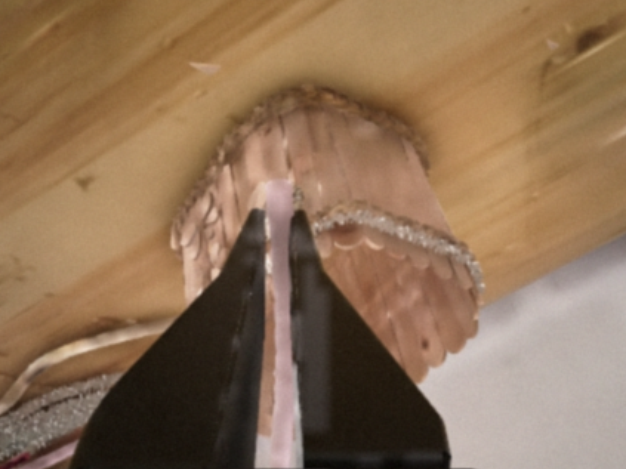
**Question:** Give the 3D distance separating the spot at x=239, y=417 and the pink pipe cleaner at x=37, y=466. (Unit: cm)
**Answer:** 36.9 cm

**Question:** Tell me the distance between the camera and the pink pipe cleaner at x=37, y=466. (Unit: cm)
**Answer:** 47.3 cm

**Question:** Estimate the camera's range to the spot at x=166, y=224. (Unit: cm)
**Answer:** 38.1 cm

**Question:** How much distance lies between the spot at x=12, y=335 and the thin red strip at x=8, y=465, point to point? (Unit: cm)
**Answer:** 9.5 cm

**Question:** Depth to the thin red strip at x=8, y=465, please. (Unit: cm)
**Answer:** 46.6 cm

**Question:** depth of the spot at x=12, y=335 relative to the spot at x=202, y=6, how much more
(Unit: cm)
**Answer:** 10.5 cm

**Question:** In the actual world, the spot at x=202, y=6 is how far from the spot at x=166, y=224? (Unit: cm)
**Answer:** 10.9 cm

